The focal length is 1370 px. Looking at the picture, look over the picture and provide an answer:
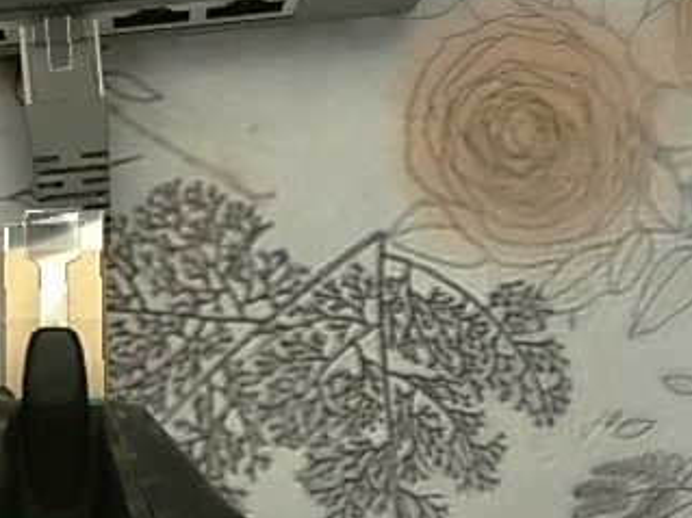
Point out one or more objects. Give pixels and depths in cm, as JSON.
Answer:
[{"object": "grey plug", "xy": [50, 74], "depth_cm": 20.3}, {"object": "black cable plug", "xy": [53, 380], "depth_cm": 14.1}]

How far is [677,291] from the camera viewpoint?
23.2 centimetres

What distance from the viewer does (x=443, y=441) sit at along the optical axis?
224 mm

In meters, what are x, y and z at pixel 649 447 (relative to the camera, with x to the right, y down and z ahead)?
(0.046, 0.030, 0.229)

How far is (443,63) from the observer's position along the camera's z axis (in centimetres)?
23.0

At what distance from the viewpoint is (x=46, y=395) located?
0.460 feet

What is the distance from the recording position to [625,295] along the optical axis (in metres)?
0.231

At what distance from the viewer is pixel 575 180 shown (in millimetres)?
231

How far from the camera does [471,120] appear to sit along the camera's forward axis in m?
0.230

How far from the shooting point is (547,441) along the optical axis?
0.743 feet
